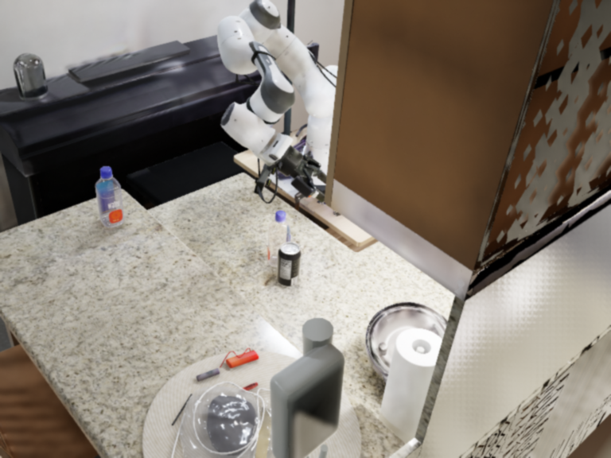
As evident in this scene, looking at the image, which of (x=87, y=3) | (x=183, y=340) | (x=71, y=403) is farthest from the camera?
(x=87, y=3)

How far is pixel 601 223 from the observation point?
1327 millimetres

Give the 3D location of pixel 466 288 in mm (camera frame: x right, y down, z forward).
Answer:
(250, 92, 1033)

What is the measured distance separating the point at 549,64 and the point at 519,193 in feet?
0.716

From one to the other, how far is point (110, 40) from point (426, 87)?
8.751ft

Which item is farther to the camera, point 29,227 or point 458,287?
point 29,227

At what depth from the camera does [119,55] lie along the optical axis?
10.684ft

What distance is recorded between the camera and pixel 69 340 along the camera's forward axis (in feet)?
5.092

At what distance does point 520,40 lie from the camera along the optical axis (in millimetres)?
810

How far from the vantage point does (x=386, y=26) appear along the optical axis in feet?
3.167

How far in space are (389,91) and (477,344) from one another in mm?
492

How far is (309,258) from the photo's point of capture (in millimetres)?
2036

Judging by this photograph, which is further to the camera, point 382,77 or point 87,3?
point 87,3

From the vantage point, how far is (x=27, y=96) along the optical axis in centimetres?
286.2

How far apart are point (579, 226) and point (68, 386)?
43.39 inches

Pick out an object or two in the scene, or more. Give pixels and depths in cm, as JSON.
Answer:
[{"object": "clear water bottle", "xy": [115, 211], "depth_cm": 186.5}, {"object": "cabinet door", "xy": [342, 46], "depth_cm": 104.7}, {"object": "clear plastic bag", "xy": [236, 420], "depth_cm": 138.2}, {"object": "black can", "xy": [286, 258], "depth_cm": 185.4}]

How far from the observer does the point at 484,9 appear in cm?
83.3

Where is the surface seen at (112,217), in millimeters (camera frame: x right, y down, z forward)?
(-541, -32, 1869)
